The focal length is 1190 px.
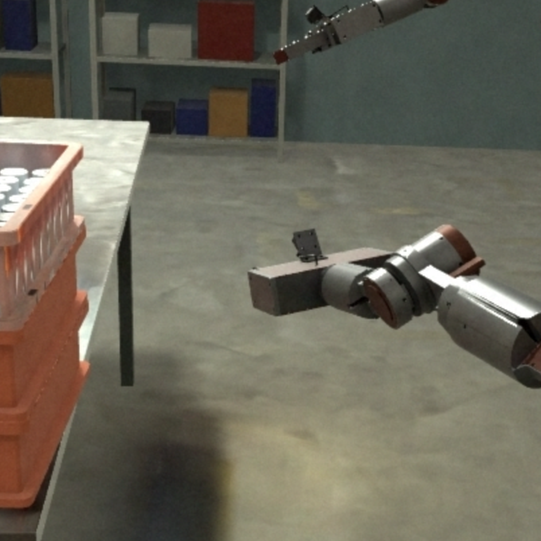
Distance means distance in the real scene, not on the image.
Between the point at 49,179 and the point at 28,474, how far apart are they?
0.390m

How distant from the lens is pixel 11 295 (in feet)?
4.800

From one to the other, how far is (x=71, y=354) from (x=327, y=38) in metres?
0.681

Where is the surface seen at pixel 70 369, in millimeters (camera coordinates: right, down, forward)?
(-304, 152, 1846)

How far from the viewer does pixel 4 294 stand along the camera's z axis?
145.0cm

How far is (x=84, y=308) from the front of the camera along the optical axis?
1860 millimetres

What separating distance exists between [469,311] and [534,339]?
6.7 centimetres

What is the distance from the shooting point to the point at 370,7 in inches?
80.28

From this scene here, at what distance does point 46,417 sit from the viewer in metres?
1.679

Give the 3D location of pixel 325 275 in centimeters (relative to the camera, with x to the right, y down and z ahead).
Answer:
(5.9, 0.5, 130.3)

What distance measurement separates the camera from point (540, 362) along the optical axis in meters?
0.994

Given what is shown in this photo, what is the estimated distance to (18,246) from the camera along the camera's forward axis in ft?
4.894

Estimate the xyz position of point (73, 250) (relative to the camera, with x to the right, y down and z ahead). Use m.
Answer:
(-0.283, -0.027, 1.759)

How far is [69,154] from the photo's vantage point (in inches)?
69.24

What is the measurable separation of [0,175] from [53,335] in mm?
257

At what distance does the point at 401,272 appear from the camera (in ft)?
3.865
